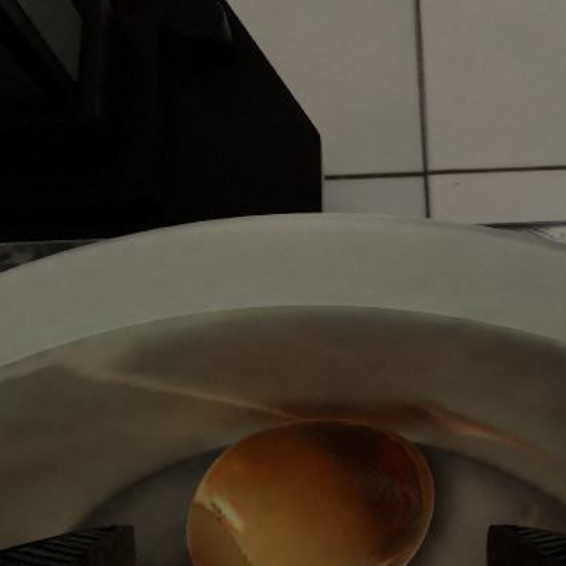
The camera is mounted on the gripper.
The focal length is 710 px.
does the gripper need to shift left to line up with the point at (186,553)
yes
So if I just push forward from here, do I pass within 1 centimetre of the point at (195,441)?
no
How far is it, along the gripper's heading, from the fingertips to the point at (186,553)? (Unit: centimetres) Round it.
~2 centimetres
